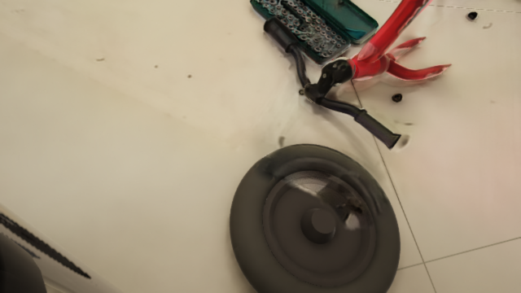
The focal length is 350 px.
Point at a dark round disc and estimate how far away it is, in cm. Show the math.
Pixel: (315, 202)
Opposite edges: (229, 218), (396, 218)
Size in pixels = 396 − 229 = 167 px
True size ≈ 28.0 cm
Depth = focal length × true size ÷ size in pixels = 350 × 28.0 ÷ 167 = 58.7 cm
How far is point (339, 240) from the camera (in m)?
0.56
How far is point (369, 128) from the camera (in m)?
0.64
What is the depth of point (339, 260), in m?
0.55
